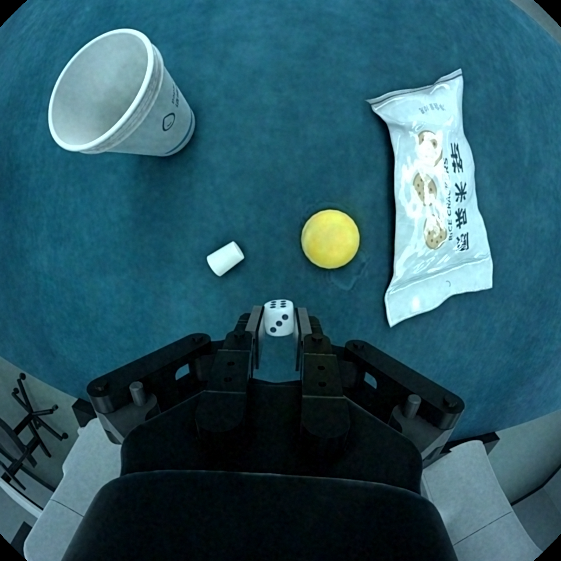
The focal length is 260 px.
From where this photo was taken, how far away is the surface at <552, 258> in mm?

The surface at <552, 258> sits about 206 millimeters away.

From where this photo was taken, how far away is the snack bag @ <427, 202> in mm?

The snack bag @ <427, 202> sits about 171 millimeters away.

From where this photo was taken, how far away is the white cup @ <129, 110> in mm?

The white cup @ <129, 110> sits about 88 millimeters away.

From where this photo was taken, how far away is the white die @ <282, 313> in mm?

The white die @ <282, 313> sits about 147 millimeters away.

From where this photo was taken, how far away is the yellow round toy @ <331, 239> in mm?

The yellow round toy @ <331, 239> sits about 187 millimeters away.

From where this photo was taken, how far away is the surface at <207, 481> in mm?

The surface at <207, 481> sits about 24 millimeters away.

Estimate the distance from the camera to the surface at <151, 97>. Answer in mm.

The camera is 96 millimeters from the surface at <151, 97>.

